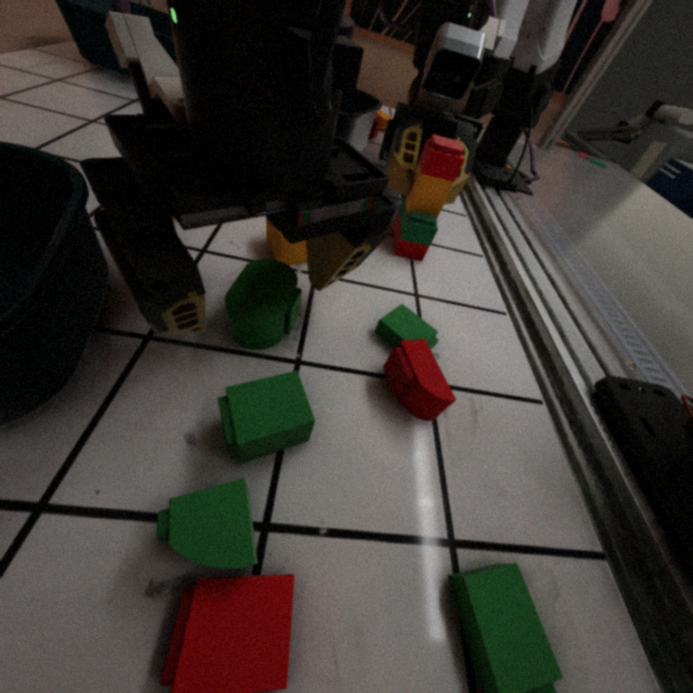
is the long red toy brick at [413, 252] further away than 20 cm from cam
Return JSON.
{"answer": true}
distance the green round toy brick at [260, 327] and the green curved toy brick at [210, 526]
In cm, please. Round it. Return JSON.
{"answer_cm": 11}
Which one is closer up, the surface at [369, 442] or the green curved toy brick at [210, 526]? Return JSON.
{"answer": "green curved toy brick at [210, 526]"}
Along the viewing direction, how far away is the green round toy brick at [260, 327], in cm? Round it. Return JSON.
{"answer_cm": 18}
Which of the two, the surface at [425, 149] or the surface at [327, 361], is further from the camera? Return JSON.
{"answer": "surface at [425, 149]"}
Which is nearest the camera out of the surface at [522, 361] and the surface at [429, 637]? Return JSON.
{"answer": "surface at [429, 637]"}
